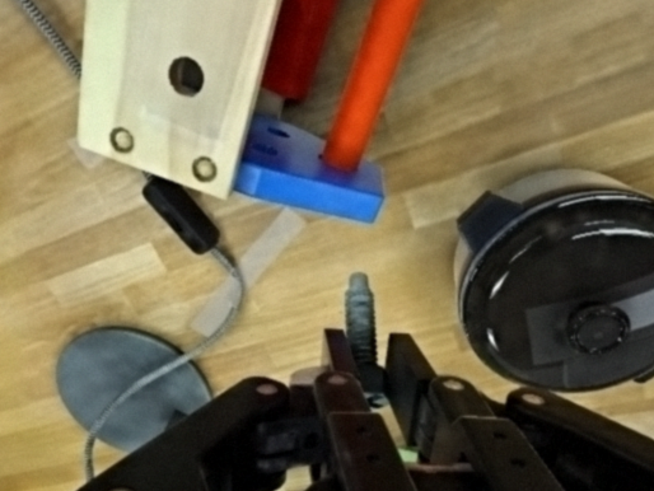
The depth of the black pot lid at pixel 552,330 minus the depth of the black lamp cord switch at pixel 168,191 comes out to -5.4 cm.
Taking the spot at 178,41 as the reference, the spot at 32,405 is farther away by 24.7 cm.
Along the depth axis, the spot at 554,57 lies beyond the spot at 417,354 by 15.5 cm.
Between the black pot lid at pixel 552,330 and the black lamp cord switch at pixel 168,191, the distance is 25.1 cm.
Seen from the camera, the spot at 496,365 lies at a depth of 29.9 cm.
